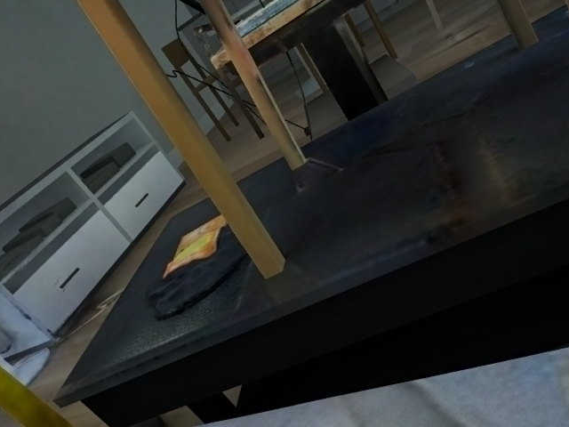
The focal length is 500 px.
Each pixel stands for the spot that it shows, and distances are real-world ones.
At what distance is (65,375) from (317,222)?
5.314ft

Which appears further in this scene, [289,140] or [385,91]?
[385,91]

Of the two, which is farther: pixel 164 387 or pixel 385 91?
pixel 385 91

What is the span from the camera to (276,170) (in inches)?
48.38

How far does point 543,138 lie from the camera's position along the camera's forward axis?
67.2cm

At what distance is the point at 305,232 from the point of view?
85.7 cm

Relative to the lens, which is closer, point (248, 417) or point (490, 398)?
point (490, 398)

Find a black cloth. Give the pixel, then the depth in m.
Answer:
(192, 271), 0.964 m

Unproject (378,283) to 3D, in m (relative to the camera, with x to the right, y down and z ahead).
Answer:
(0.132, 0.098, 0.700)

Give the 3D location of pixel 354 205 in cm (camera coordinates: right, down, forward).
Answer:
(11.7, -1.3, 83.3)

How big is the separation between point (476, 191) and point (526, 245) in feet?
0.305

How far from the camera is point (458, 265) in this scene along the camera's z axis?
2.192 feet

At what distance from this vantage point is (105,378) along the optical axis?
0.843 metres

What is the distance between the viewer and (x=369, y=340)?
997mm

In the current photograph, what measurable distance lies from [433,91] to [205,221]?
1.972ft

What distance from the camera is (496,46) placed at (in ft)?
3.481

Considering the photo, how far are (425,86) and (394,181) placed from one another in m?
0.395

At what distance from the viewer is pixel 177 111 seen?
68.6 centimetres
